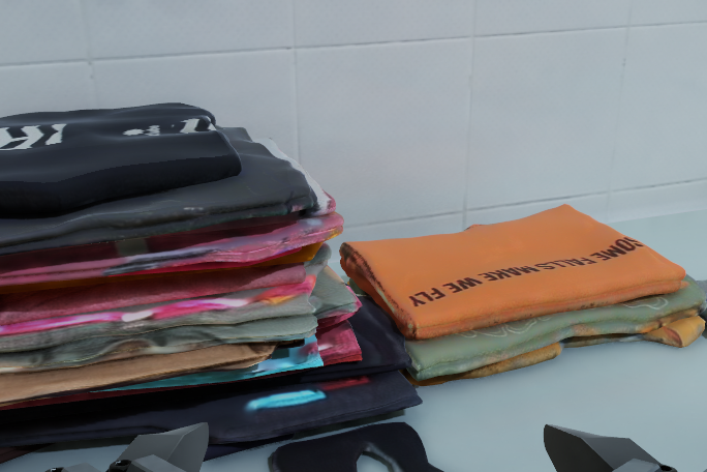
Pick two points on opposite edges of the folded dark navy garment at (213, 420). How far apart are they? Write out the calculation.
Actual size ≈ 26.8 cm
Edge pixels: (31, 445), (417, 393)
Size in the image = √((417 − 31)² + (445 − 393)²) = 389 px
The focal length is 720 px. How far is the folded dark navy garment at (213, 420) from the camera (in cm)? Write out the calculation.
Distance from the camera = focal length × actual size / size in the image = 720 × 26.8 / 389 = 49.6 cm
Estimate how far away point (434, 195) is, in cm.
82.2
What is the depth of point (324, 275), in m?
0.54
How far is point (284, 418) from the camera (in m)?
0.49
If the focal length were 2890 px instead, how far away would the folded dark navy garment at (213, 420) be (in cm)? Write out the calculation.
Distance from the camera = focal length × actual size / size in the image = 2890 × 26.8 / 389 = 199.1 cm
